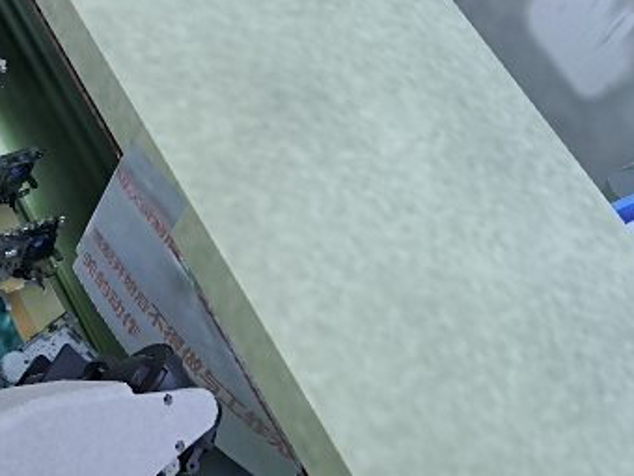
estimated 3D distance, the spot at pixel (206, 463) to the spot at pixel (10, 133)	41.3 cm.
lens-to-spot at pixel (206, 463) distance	100.7 cm.
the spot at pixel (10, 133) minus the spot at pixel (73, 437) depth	50.9 cm.
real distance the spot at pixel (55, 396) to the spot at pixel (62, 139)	58.6 cm.
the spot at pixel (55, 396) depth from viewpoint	60.3 cm.
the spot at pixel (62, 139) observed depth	113.8 cm.
